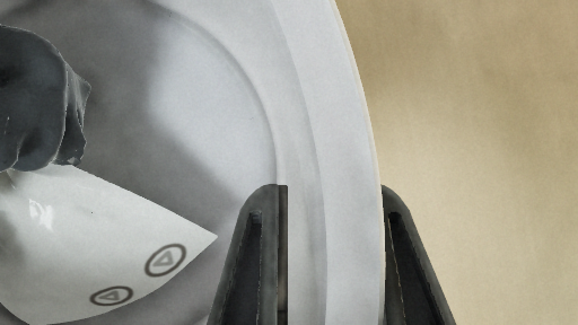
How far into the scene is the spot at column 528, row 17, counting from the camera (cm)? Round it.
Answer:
about 41cm
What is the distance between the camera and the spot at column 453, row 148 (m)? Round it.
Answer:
about 0.41m
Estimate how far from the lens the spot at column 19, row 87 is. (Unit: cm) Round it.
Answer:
about 23cm
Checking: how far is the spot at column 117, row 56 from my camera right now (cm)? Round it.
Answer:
about 34cm
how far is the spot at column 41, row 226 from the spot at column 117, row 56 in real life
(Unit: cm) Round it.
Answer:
about 10cm
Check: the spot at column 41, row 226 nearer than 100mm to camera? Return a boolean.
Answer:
false
